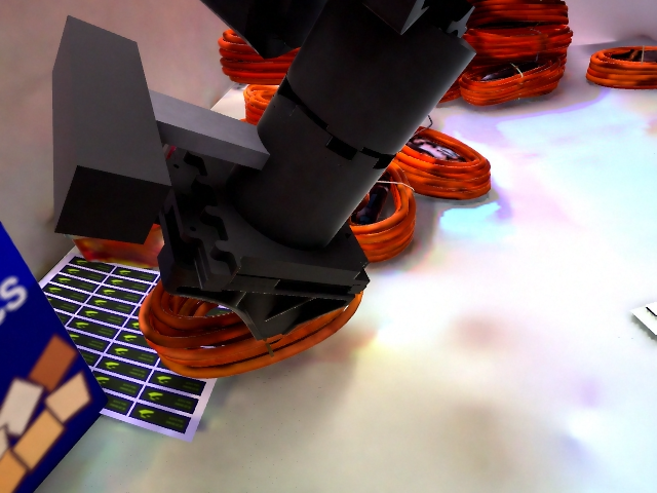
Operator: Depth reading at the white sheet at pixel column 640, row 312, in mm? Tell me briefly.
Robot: 347 mm, roughly.
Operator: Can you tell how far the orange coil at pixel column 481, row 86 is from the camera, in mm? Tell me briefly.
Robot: Estimated at 644 mm.
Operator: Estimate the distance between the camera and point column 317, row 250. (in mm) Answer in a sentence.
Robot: I'd say 216 mm.
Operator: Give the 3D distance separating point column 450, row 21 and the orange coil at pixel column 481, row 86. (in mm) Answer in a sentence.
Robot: It comes to 536 mm.
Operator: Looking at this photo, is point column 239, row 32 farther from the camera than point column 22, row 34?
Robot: No
